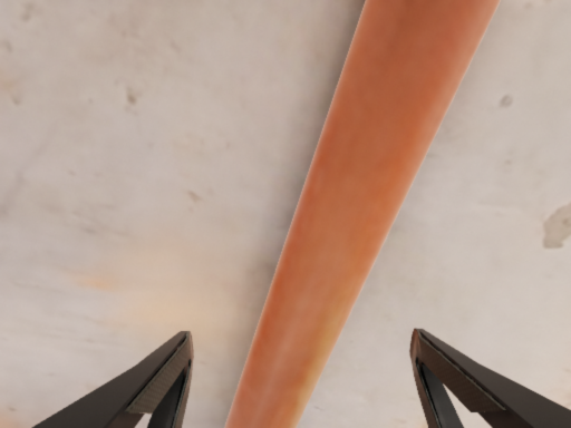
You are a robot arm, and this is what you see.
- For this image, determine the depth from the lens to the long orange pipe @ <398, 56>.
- 14.8cm
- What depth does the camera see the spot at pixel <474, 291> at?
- 27.3cm
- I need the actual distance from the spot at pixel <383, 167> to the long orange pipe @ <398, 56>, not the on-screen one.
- 4.9cm
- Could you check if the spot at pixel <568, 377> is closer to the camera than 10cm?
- nope
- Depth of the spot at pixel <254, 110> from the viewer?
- 21.3cm
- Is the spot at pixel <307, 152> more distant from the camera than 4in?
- yep
